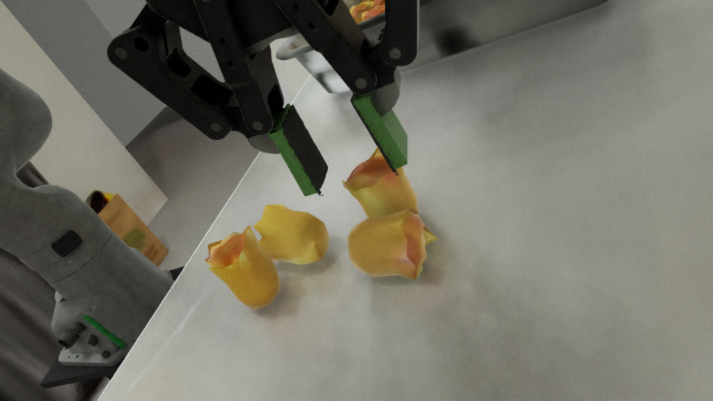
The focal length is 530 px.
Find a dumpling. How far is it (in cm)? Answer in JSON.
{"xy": [392, 251], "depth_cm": 23.3}
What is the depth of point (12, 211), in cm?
65.6
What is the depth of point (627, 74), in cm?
28.6
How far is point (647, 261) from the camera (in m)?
0.190
